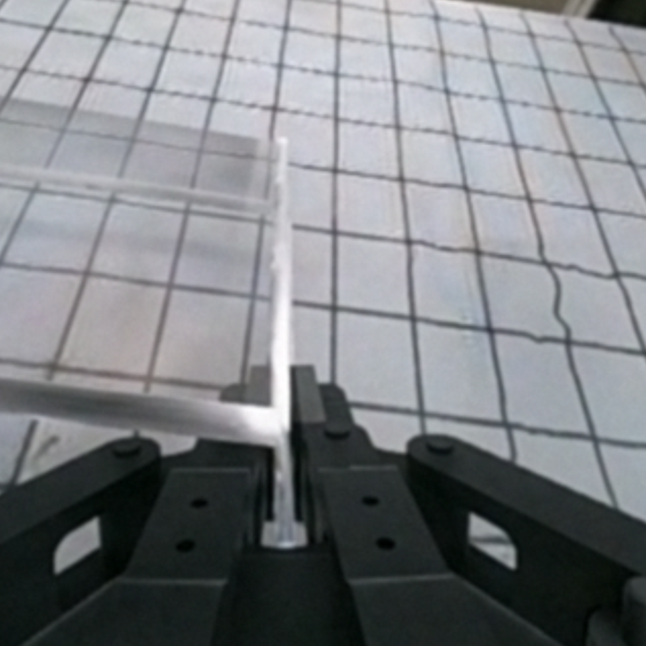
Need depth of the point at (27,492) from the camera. 0.093 meters
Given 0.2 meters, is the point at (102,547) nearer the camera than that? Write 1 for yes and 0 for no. 1
